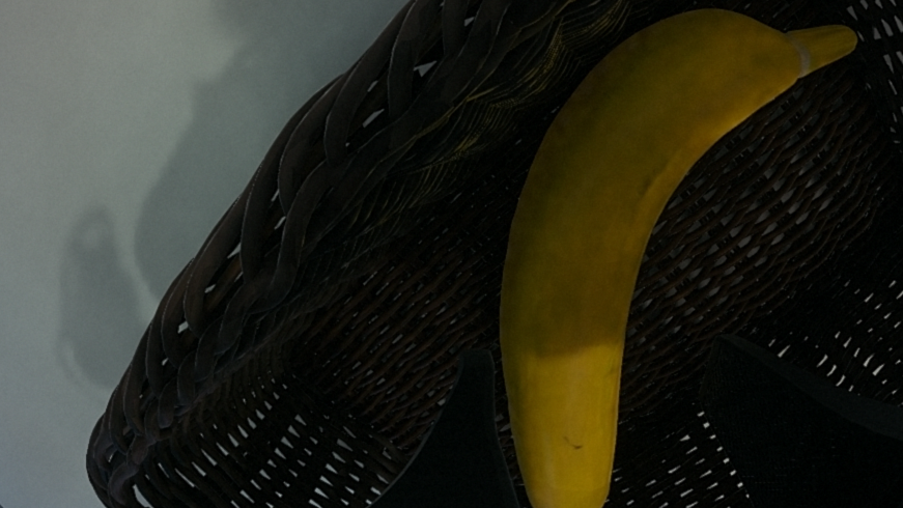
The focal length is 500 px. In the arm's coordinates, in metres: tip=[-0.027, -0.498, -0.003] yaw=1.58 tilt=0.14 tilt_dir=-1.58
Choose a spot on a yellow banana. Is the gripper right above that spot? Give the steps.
Yellow banana: at (565, 277)
Going straight down, the gripper lands at: (594, 354)
Offset right in the image ≈ -0.011 m
Offset up in the image ≈ 0.023 m
Image right, in the arm's axes = (cos(yaw), sin(yaw)) = (cos(1.58), sin(1.58)) = (-0.009, 1.000)
Image up, in the arm's axes = (-sin(yaw), cos(yaw)) = (-1.000, -0.009)
Move = offset right · image right + offset up · image up = -0.011 · (-0.009, 1.000) + 0.023 · (-1.000, -0.009) = (-0.023, -0.011) m
Target = tip + move = (-0.027, -0.498) + (-0.023, -0.011) = (-0.050, -0.509) m
Distance to move = √((-0.023)² + (-0.011)²) = 0.025 m
Lined up (within 0.02 m)? 0.025 ≥ 0.02, so no
